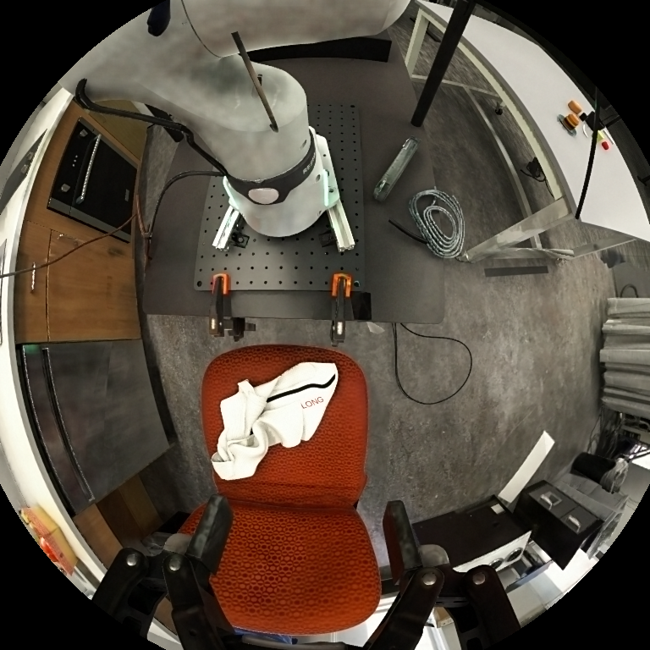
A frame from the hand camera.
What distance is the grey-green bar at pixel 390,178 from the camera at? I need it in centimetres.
38.0
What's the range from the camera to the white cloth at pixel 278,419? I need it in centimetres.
63.9
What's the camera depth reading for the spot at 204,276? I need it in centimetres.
40.7
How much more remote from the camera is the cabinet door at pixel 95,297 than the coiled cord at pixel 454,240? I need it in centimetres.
36.3
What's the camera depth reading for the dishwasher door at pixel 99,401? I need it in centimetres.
68.0
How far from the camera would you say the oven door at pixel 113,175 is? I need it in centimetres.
84.0
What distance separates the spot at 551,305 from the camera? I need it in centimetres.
115.0
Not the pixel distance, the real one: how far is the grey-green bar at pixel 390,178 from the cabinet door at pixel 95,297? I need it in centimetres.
121.9
